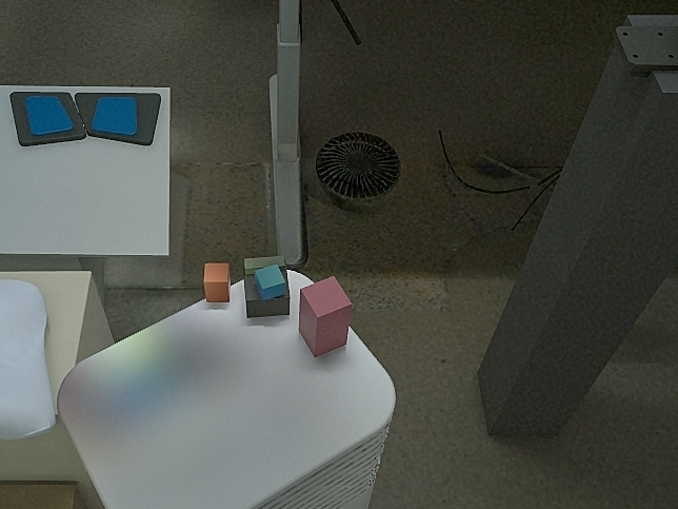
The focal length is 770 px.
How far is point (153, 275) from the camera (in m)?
1.765
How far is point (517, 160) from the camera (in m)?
1.989
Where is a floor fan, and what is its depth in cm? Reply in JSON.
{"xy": [351, 188], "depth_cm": 182.9}
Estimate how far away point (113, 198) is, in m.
1.504
